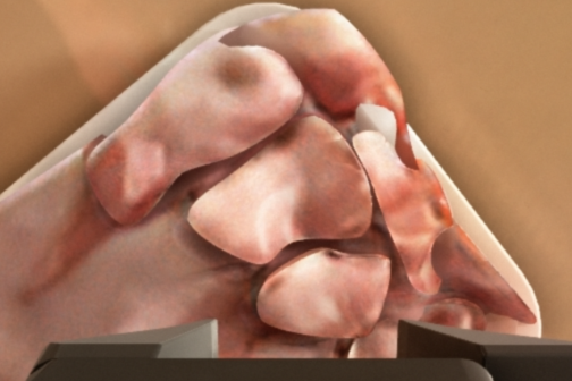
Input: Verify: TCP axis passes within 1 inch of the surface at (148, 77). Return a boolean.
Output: false
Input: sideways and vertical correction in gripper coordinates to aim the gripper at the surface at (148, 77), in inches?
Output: 1.8 inches left, 2.1 inches up
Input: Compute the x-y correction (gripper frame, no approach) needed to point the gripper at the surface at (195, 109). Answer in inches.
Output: 1.2 inches left, 1.9 inches up
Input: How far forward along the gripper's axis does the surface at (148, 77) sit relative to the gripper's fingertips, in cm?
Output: 6.3 centimeters
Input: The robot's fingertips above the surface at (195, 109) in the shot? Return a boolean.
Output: false
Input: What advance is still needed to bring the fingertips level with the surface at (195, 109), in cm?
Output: 5.2 centimeters
